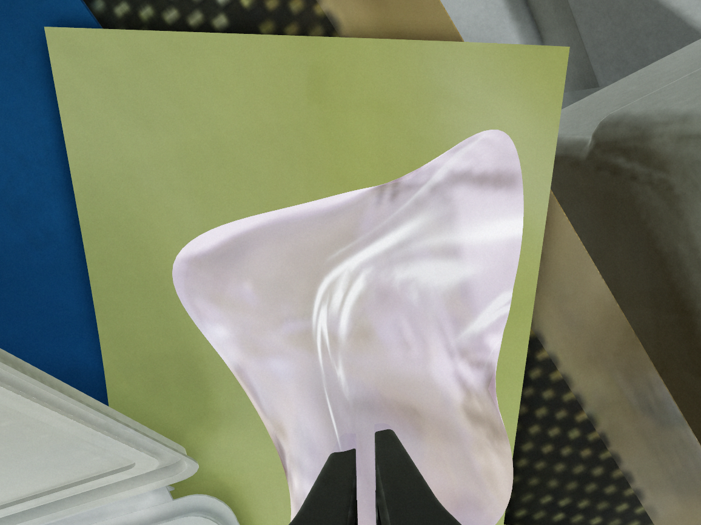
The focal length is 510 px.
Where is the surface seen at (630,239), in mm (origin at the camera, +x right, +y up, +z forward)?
(110, 9, 201)

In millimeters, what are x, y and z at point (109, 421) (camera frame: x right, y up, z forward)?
(-52, -34, 109)

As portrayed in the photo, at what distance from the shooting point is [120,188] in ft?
0.416

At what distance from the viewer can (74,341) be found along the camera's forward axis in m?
0.147

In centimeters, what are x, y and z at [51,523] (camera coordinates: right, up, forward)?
(-8.9, -7.8, 15.1)

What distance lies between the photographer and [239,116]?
0.120 m

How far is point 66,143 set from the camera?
12.3 cm

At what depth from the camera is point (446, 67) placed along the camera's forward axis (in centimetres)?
11.6

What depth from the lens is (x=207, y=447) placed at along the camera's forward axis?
151 millimetres

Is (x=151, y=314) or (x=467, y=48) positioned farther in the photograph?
(x=151, y=314)

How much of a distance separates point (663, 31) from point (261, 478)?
50.1 cm

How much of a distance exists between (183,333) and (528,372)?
0.328ft

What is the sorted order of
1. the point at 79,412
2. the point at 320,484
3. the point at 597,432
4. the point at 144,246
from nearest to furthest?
the point at 320,484 → the point at 79,412 → the point at 144,246 → the point at 597,432

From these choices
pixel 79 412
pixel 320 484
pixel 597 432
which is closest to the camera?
pixel 320 484

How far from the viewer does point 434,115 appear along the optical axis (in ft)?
0.390

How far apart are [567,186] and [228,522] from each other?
0.664 feet

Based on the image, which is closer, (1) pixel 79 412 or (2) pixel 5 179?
(1) pixel 79 412

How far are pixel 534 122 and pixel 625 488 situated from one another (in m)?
0.120

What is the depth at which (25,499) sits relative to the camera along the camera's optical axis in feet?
0.455

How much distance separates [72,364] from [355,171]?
0.101 meters

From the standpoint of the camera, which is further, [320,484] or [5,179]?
[5,179]

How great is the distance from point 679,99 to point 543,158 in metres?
0.071

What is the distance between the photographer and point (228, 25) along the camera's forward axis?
0.417ft
